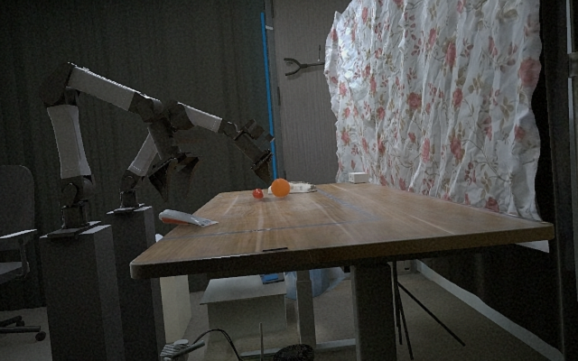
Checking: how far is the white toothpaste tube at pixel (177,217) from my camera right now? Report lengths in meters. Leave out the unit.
1.13
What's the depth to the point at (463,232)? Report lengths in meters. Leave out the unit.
0.76
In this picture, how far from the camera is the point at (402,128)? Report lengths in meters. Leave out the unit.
1.50
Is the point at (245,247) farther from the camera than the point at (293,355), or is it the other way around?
point at (293,355)
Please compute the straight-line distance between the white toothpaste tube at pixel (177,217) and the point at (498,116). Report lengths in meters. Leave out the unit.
0.81
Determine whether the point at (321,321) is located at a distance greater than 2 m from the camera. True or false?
true
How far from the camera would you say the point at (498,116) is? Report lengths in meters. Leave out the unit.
0.96
